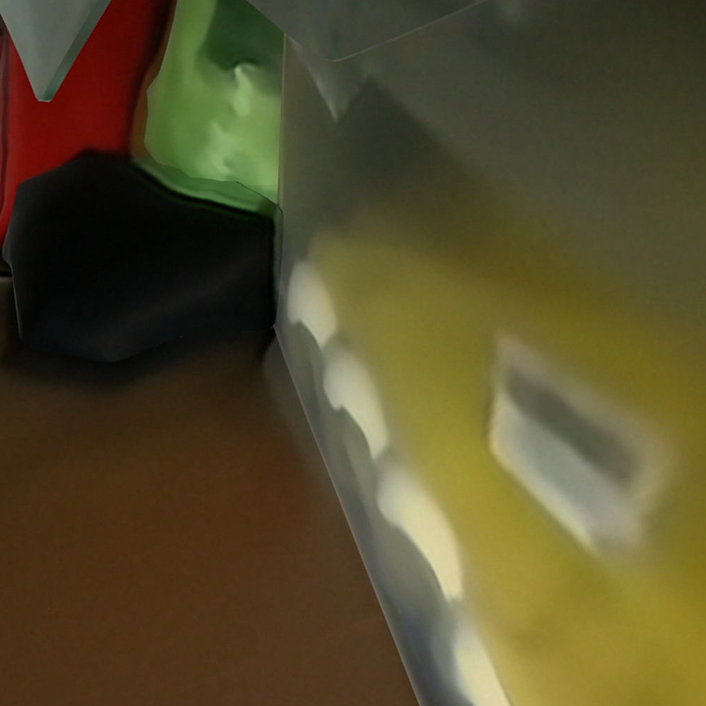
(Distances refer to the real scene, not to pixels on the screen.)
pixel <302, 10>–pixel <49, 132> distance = 25.0 cm.
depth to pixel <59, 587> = 15.8 cm.
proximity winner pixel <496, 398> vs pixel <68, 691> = Pixel <496, 398>.
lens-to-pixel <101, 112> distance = 25.9 cm.
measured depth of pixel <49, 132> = 26.1 cm.
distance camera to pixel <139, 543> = 17.1 cm.
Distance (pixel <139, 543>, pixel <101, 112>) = 22.3 cm.
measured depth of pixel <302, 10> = 7.6 cm.
